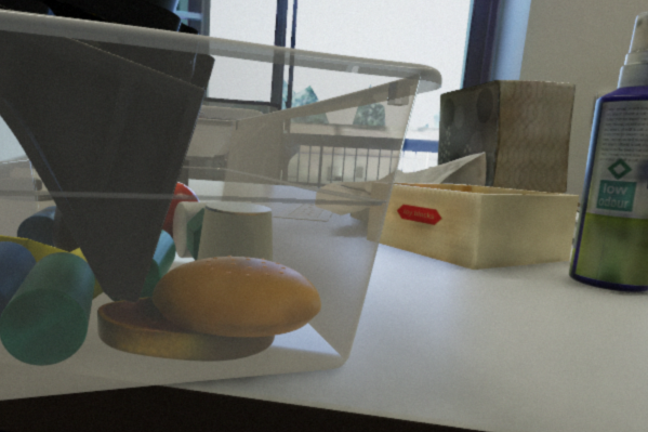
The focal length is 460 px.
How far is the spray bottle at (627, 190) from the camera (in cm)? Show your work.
Actual size ≈ 14.0 cm
Edge pixels: (611, 290), (644, 85)
Apparent size = √((644 - 611)² + (290 - 85)²) = 208 px
Depth = focal length × actual size / apparent size = 460 × 14.0 / 208 = 31.0 cm
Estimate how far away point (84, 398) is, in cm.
16.9
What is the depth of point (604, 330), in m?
0.24
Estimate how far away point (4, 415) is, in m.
0.18
